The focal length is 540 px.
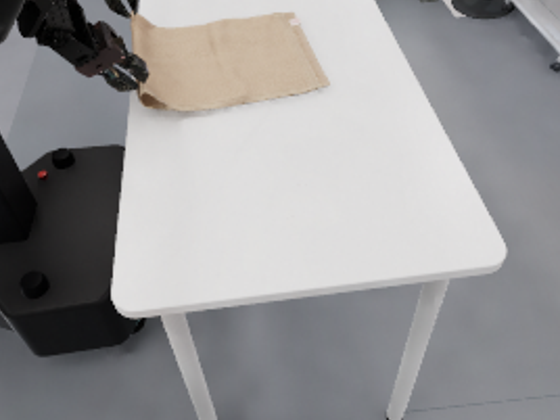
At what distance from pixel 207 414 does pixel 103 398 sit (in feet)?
1.347

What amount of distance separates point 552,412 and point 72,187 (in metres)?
1.468

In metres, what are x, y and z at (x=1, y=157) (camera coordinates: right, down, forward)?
(-0.720, -0.137, 1.350)

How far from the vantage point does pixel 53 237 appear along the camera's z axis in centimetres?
148.1

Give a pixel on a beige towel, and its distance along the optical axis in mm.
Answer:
(189, 67), 1149 mm

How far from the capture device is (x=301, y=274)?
81.4 cm

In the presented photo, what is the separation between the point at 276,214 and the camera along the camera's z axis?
89.2 cm

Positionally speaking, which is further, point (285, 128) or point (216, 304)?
point (285, 128)

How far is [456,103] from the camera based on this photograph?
91.28 inches

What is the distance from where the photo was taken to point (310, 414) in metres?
1.469

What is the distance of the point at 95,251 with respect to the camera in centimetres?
144.4

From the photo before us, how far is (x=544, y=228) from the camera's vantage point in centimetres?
186.6

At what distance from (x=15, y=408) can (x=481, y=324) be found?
1.340 metres

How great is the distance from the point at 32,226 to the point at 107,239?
23.4cm

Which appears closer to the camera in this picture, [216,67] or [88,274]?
[216,67]

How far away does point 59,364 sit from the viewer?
1566 mm

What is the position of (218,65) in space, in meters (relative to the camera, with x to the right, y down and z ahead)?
(-0.137, -0.317, 1.155)

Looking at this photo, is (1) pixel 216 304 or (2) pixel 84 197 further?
(2) pixel 84 197
